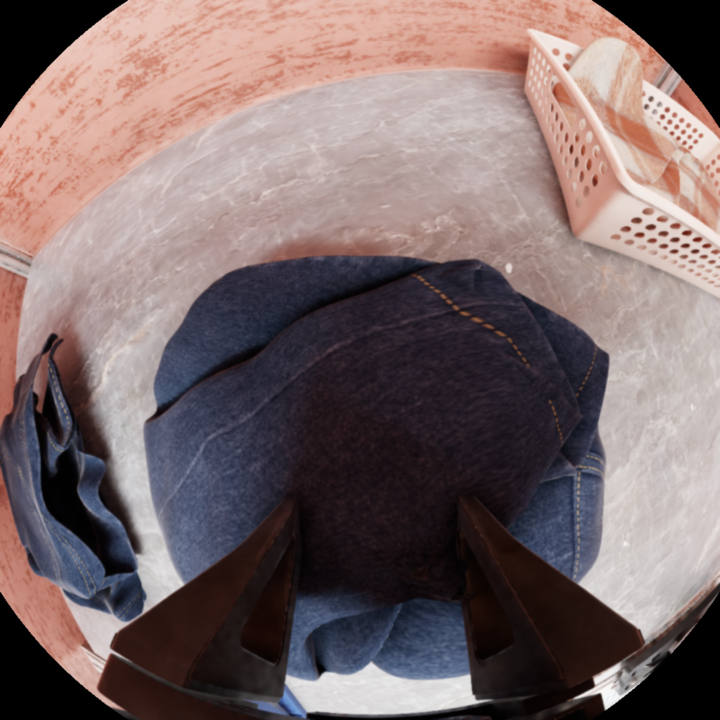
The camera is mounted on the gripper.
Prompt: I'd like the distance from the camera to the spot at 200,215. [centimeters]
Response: around 21.4 cm

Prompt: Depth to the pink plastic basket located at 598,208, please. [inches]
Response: around 5.2 in

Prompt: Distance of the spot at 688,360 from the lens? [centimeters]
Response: around 15.0 cm

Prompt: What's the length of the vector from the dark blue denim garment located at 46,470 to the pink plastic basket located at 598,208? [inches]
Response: around 19.4 in

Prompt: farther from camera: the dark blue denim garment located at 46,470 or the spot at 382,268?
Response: the dark blue denim garment located at 46,470

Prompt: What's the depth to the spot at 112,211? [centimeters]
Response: around 23.9 cm

